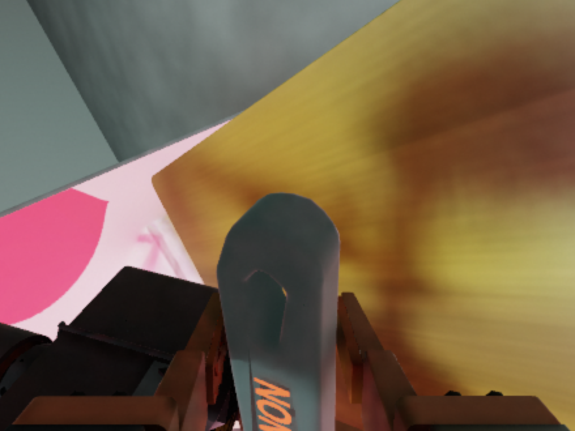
Prompt: Give me the depth of the frying pan at 294,359. I need it in centimeters. Tell me briefly.
Response: Close to 10.2 cm.

Prompt: Distance of the point at 186,422 from the lens? I need it in centimeters. Answer in a sentence.
Response: It's about 7.9 cm away.

Prompt: Is the point at 145,51 more in the foreground than the point at 441,13?
Response: no

Prompt: Find the depth of the point at 464,71. I need it in centimeters. Tell me briefly.
Response: Roughly 15.6 cm from the viewpoint.

Prompt: farther from camera: the point at 332,37 or the point at 229,7? Answer in a sentence.
Response: The point at 229,7 sits farther back.

Prompt: Estimate depth: the point at 305,192. I need it in centimeters. Tell me briefly.
Response: Approximately 27.2 cm.

Prompt: Estimate how far the point at 145,51 lies from the frying pan at 294,359 in the physical scene. I need it in centimeters. Tell me briefly.
Response: approx 197.0 cm

